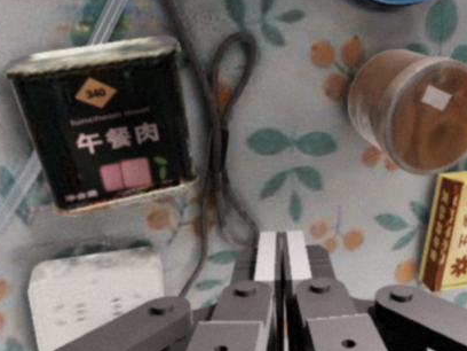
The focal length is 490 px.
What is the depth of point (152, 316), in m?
0.106
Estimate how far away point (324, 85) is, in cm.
38.0
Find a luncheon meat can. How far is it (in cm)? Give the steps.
Location: (100, 115)
Edges: (89, 47), (115, 206)
Size in the image = √((115 - 89)² + (206 - 47)²) = 161 px
True size ≈ 9.6 cm
Distance from the camera = focal length · true size / size in the image = 490 · 9.6 / 161 = 29.2 cm
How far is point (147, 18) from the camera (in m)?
0.320
